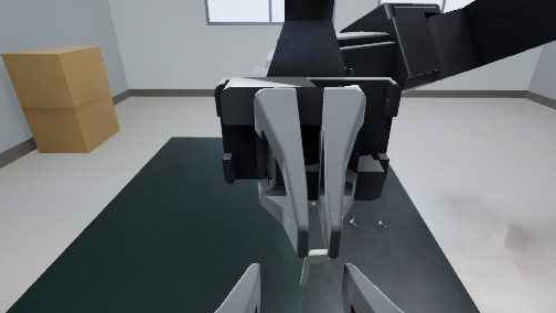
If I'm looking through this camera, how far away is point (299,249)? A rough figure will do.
10 centimeters
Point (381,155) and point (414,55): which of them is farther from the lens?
Point (414,55)
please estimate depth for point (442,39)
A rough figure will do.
42 centimeters
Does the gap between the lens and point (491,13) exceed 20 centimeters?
Yep
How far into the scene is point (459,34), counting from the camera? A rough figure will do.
43 centimeters
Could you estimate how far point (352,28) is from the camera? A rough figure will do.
40 centimeters
